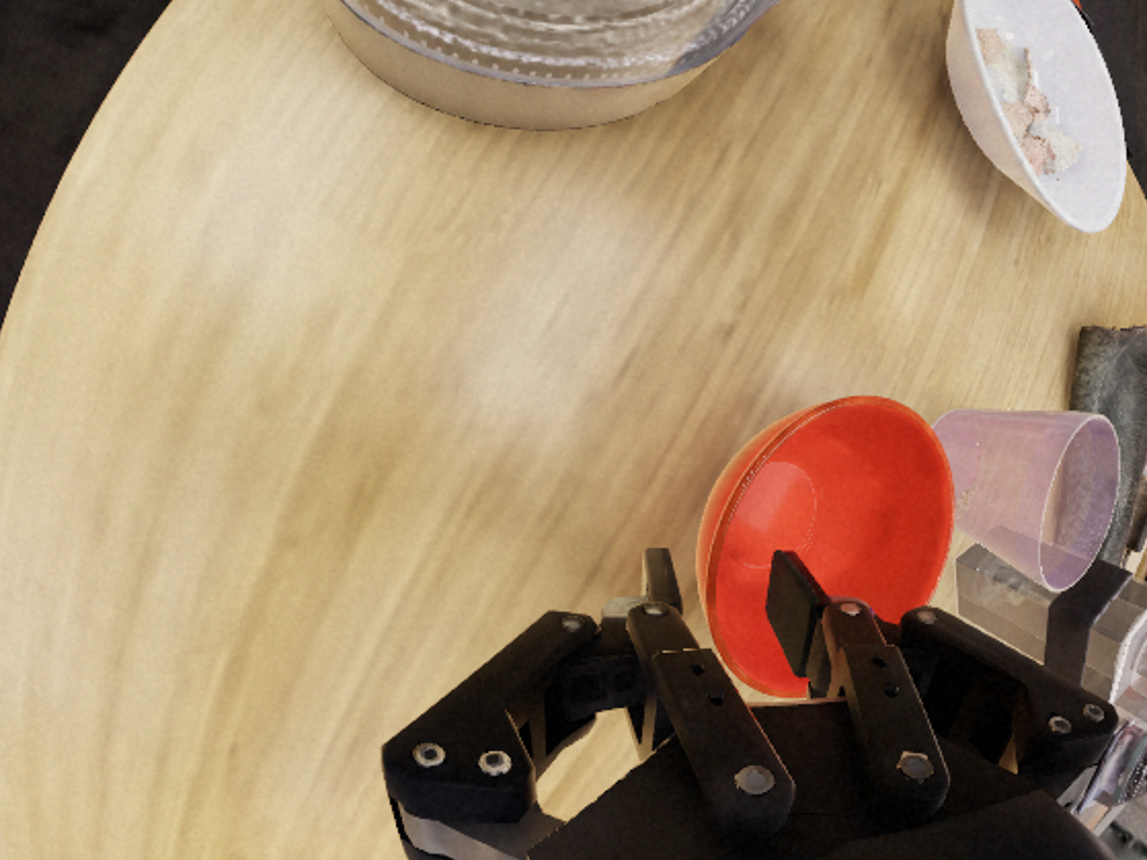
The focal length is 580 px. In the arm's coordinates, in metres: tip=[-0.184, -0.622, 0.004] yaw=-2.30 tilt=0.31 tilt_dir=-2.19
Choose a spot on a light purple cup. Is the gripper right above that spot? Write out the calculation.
Light purple cup: at (1031, 503)
Spot straight below the gripper: (704, 565)
Gap right in the picture ≈ 0.124 m
Gap up in the picture ≈ 0.020 m
Picture right, in the arm's axes = (cos(yaw), sin(yaw)) = (cos(-2.30), sin(-2.30)) = (-0.666, -0.746)
Picture up, in the arm's axes = (-sin(yaw), cos(yaw)) = (0.746, -0.666)
Move = gap right × picture right + gap up × picture up = 0.124 × (-0.666, -0.746) + 0.020 × (0.746, -0.666) = (-0.068, -0.106) m
Target = tip + move = (-0.184, -0.622) + (-0.068, -0.106) = (-0.252, -0.728) m
Length of the move = √((-0.068)² + (-0.106)²) = 0.126 m
Lined up (within 0.02 m)? 0.126 ≥ 0.02, so no
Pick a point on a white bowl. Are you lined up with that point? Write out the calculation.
White bowl: at (1080, 118)
Spot straight below the gripper: (704, 565)
Gap right in the picture ≈ 0.261 m
Gap up in the picture ≈ 0.225 m
Picture right, in the arm's axes = (cos(yaw), sin(yaw)) = (cos(-2.30), sin(-2.30)) = (-0.666, -0.746)
Picture up, in the arm's axes = (-sin(yaw), cos(yaw)) = (0.746, -0.666)
Move = gap right × picture right + gap up × picture up = 0.261 × (-0.666, -0.746) + 0.225 × (0.746, -0.666) = (-0.006, -0.345) m
Target = tip + move = (-0.184, -0.622) + (-0.006, -0.345) = (-0.190, -0.967) m
Length of the move = √((-0.006)² + (-0.345)²) = 0.345 m
Lined up (within 0.02 m)? 0.345 ≥ 0.02, so no
